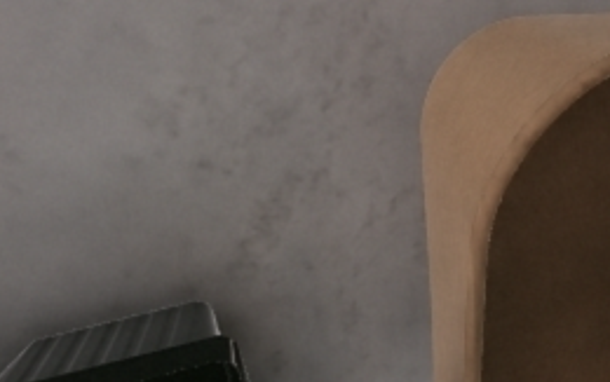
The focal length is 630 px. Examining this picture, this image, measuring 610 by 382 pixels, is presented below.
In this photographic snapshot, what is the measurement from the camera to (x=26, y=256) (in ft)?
0.63

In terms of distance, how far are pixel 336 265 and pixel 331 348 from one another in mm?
30

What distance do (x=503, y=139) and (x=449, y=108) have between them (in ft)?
0.10

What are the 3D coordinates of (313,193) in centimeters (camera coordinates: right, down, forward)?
(0.4, 0.0, 18.8)

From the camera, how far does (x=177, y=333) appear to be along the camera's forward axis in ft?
0.58

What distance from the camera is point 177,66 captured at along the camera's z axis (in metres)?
0.17

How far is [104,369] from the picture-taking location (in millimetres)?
161

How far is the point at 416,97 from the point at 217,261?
0.07 metres

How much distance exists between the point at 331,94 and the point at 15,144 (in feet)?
0.25

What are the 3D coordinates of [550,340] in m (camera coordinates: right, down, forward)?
(0.064, 0.040, 0.158)

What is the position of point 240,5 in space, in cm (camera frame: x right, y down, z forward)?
(-1.5, -4.7, 16.5)

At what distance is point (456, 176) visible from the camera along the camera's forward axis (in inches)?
4.08

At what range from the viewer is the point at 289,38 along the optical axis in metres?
0.17

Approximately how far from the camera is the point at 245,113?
17.7 centimetres

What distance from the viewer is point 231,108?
0.579 ft

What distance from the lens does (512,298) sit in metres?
0.15
